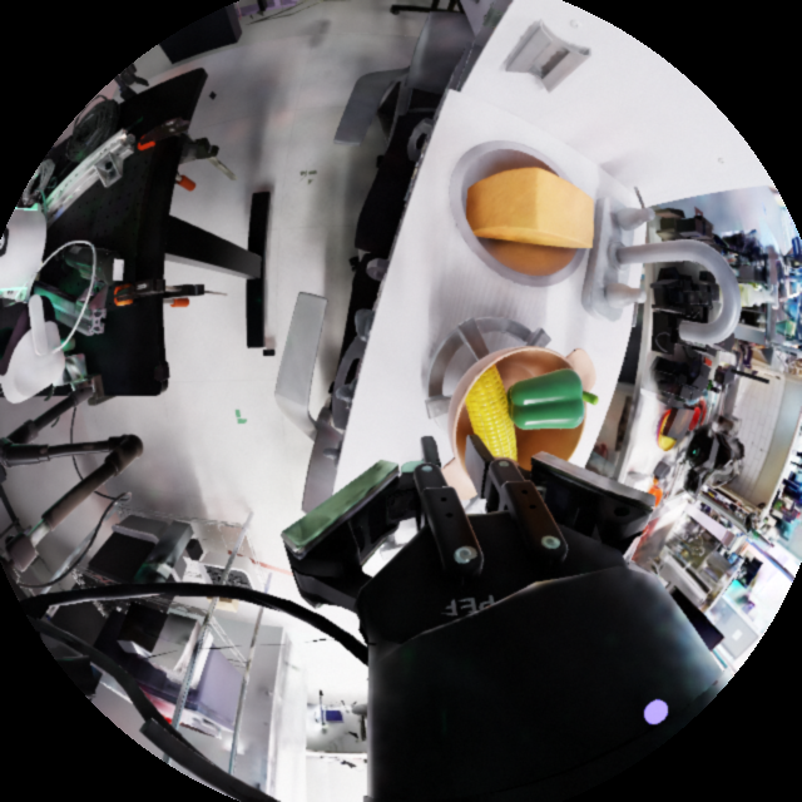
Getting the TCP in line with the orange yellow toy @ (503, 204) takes 0.06 metres to the right and 0.18 metres up.
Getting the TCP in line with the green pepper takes 0.09 metres to the right and 0.02 metres up.
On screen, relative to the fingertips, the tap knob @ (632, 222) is higher.
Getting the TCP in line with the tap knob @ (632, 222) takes 0.22 metres to the right and 0.20 metres up.
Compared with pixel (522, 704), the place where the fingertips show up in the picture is higher.
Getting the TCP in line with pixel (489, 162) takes 0.07 metres to the right and 0.26 metres up.
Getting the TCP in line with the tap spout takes 0.22 metres to the right and 0.16 metres up.
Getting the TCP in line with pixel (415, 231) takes 0.01 metres to the left and 0.16 metres up.
